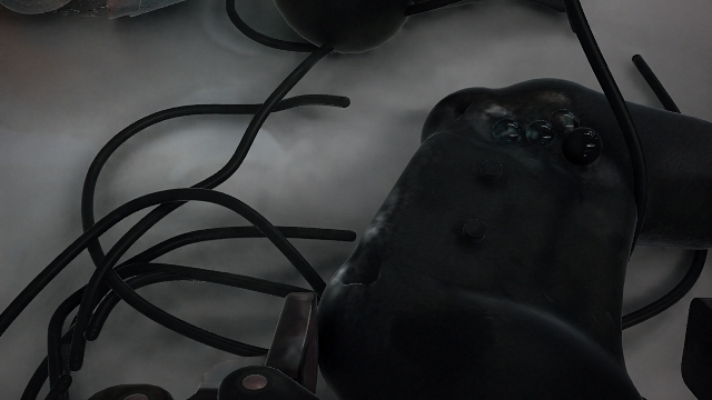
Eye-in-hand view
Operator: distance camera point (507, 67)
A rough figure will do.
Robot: 27 cm.
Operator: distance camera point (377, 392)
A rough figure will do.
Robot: 14 cm.
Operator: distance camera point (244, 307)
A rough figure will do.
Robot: 22 cm.
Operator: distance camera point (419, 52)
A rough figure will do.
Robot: 27 cm.
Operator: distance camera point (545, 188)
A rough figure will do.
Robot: 18 cm.
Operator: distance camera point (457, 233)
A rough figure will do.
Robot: 17 cm.
